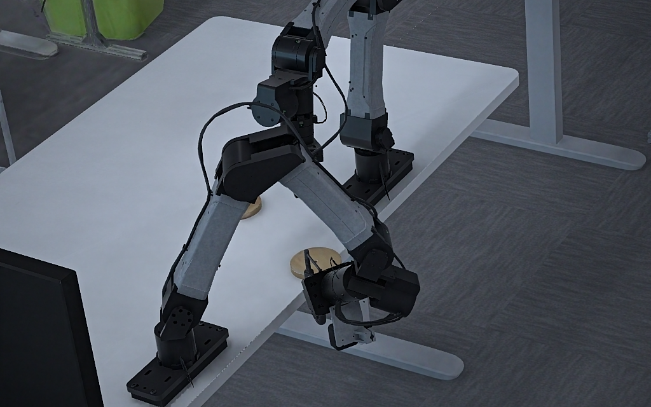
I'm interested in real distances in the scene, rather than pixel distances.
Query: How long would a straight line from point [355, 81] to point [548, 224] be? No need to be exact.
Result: 5ft
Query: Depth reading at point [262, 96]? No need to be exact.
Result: 9ft
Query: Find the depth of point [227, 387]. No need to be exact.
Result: 13ft
